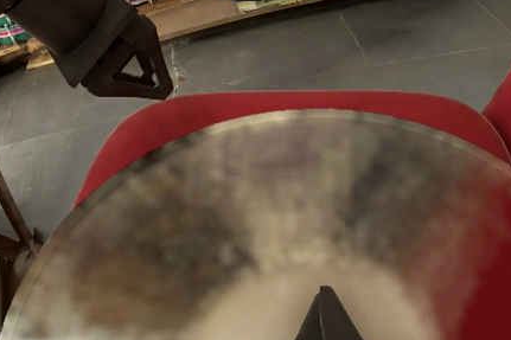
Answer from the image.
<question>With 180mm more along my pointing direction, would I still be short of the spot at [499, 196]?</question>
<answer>no</answer>
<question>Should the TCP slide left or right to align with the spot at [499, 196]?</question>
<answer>That's right.</answer>
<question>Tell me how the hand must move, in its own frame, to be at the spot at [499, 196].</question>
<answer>You'd move 93mm to the right, 15mm down and 87mm forward.</answer>
